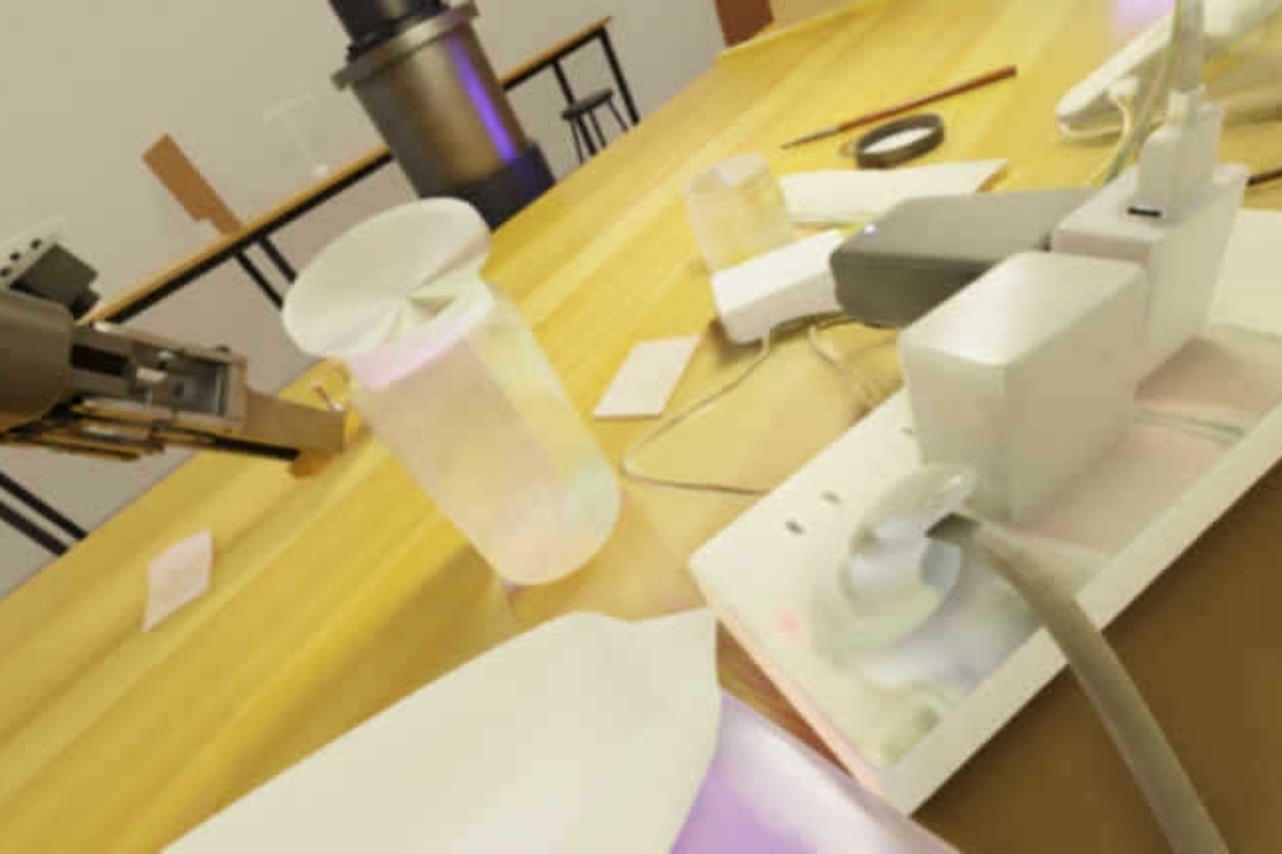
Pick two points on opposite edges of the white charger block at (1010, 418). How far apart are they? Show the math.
Real span ≈ 5.6 cm
Edge pixels: (1000, 519), (1027, 251)
Apparent span = sqrt((1027 - 1000)^2 + (519 - 251)^2) = 269 px
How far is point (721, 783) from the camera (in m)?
0.081
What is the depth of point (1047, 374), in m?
0.107
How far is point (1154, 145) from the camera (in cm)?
11.2
